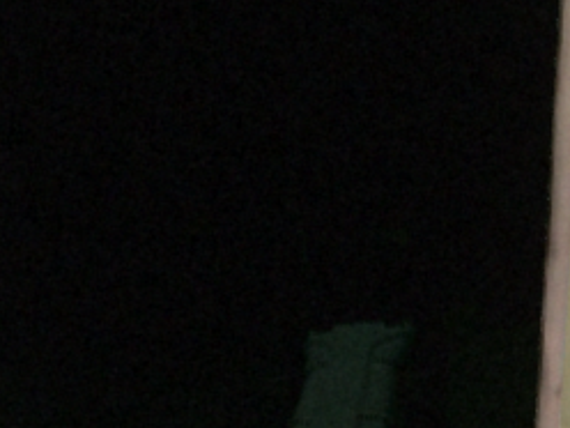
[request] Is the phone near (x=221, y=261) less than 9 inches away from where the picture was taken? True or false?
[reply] True
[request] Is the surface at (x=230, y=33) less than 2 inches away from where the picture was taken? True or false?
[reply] False
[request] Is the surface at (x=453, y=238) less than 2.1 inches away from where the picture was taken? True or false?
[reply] False
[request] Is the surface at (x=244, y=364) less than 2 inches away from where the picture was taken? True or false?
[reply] False
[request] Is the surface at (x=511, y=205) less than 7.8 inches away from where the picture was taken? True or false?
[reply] True
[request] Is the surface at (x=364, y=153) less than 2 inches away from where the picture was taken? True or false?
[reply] False
